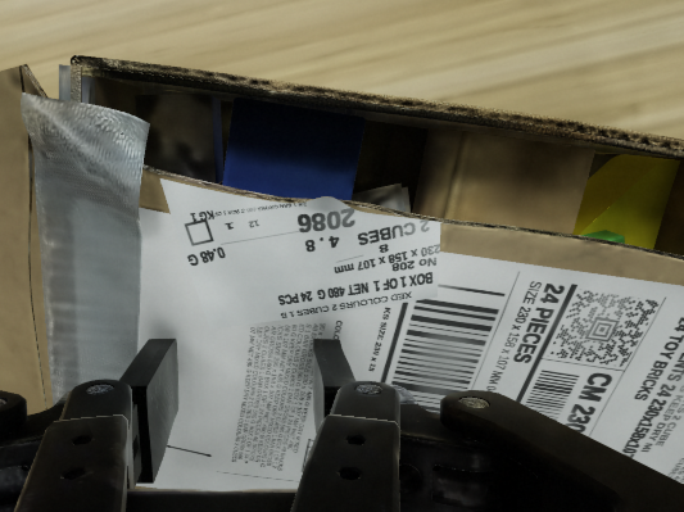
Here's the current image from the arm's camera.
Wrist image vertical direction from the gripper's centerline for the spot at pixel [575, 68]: up
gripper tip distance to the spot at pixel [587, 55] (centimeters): 22
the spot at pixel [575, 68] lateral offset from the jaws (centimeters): right 15
